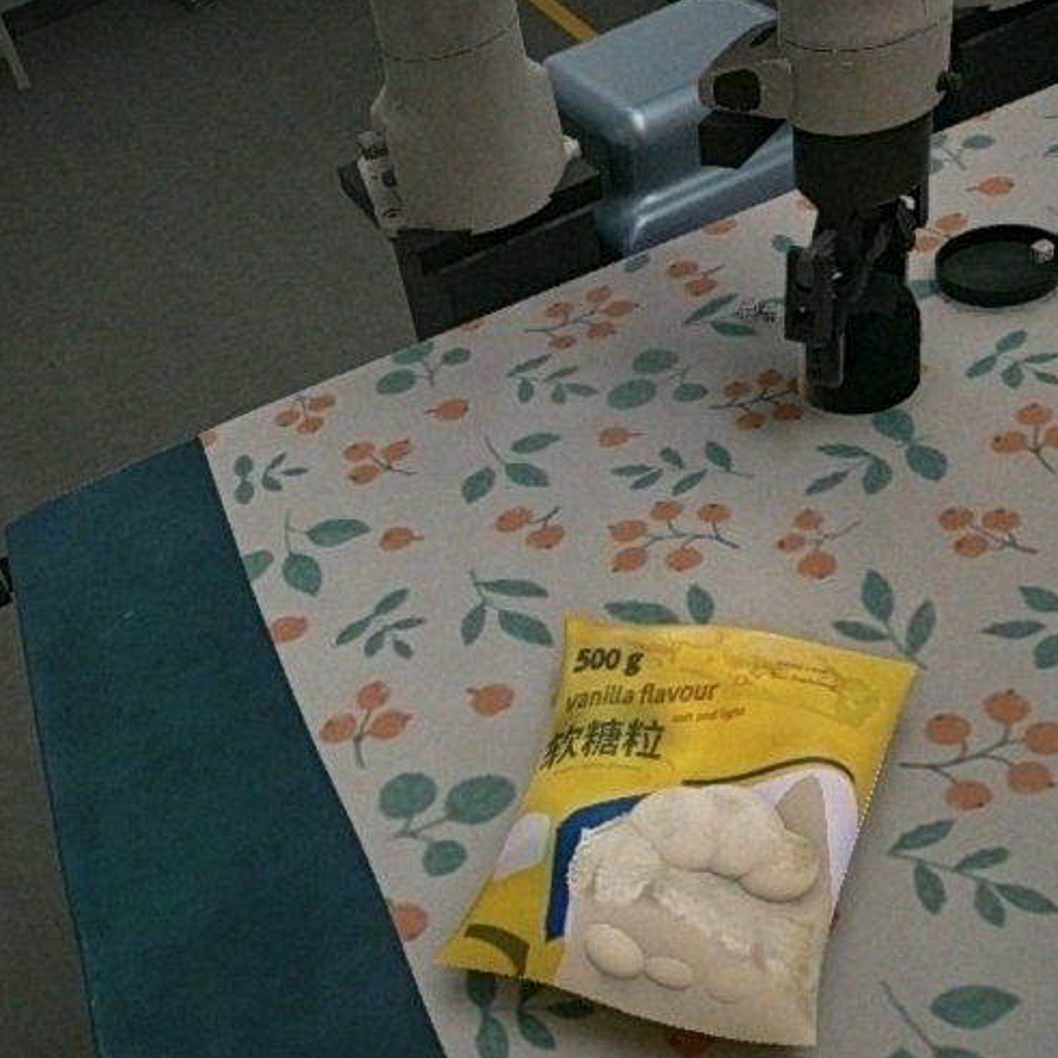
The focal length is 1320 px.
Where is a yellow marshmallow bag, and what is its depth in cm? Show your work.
Position in the image: (658, 858)
Edge pixels: (533, 775), (848, 860)
Size in pixels = sqrt((848 - 533)^2 + (860 - 775)^2) = 326 px
Real size: about 15.6 cm
Distance from the camera = focal length * real size / size in pixels = 1320 * 15.6 / 326 = 63.2 cm
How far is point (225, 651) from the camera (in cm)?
85.0
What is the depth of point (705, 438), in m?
0.87
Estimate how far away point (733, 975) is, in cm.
55.6
